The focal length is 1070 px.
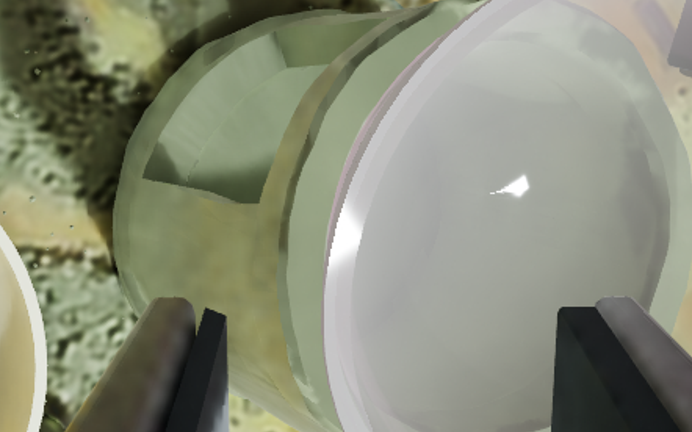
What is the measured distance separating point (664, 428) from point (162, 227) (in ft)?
0.399

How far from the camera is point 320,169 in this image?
0.433ft

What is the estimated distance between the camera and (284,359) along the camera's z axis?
0.135 meters

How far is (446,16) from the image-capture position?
139 millimetres

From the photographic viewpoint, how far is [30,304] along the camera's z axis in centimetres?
17.0

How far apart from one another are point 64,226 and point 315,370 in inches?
3.09

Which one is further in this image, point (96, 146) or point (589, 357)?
point (96, 146)

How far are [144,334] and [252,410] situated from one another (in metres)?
0.139

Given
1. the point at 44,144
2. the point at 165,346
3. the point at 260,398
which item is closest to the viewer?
the point at 165,346

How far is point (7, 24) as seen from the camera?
0.614ft

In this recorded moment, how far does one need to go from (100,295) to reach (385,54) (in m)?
0.089

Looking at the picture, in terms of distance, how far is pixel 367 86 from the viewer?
13.4 centimetres

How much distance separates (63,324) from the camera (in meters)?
0.196

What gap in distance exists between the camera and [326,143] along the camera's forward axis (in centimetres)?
13.2

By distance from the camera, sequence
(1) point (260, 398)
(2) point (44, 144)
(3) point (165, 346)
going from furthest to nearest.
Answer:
(2) point (44, 144) > (1) point (260, 398) > (3) point (165, 346)

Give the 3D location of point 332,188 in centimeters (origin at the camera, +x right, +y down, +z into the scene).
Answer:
(-0.2, -0.3, 13.3)

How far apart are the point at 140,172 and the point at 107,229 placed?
14 millimetres

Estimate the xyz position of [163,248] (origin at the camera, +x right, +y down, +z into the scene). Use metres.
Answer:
(-0.030, 0.005, 0.178)

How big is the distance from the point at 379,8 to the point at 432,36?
0.083m

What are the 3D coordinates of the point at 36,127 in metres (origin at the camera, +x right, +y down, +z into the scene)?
(-0.056, -0.016, 0.191)

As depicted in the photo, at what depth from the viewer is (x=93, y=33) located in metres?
0.195

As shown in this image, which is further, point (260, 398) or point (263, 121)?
point (263, 121)

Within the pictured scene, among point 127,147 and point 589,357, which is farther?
point 127,147
